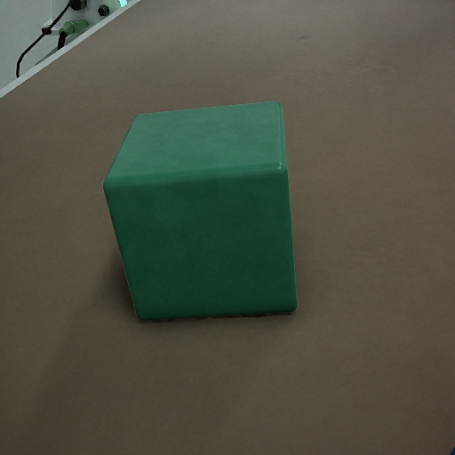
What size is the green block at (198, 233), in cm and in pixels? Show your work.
Physical size ≈ 6.6 cm
Endpoints: (190, 109), (205, 317)
Size in the image = √((205 - 190)² + (317 - 109)²) = 209 px
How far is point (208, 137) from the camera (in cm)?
17.2
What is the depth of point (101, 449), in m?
0.143
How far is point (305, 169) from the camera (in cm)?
25.6
